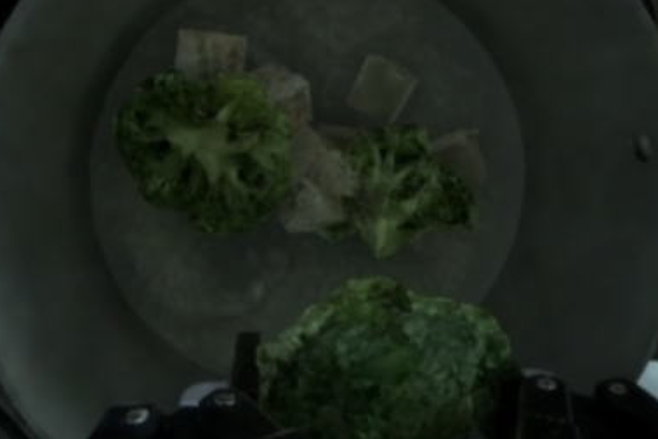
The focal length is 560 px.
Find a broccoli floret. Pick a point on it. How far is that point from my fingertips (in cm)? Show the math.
Where the fingertips would meet: at (358, 349), depth ≈ 17.2 cm
Broccoli floret: at (181, 144), depth ≈ 17.5 cm
Ahead = object depth - fingertip depth = 17.5 - 17.2 = 0.3 cm
Right of the fingertips ≈ -5.7 cm
Down from the fingertips ≈ -6.6 cm
Total distance = sqrt(ahead^2 + right^2 + down^2) = sqrt(0.3^2 + (-5.7)^2 + (-6.6)^2) = 8.7 cm
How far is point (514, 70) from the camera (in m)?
0.194
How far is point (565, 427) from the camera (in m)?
0.099
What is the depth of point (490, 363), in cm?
13.6
